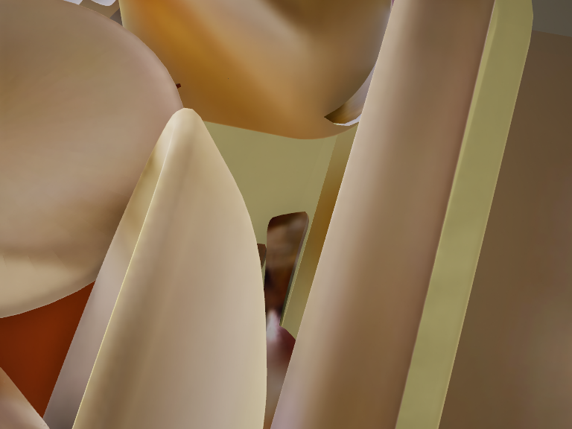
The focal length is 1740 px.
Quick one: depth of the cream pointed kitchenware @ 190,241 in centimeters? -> 20.9
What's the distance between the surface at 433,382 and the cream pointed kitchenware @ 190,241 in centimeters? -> 17.9
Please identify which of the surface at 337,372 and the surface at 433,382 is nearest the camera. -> surface at 337,372
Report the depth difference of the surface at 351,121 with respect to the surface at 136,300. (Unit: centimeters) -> 16.7
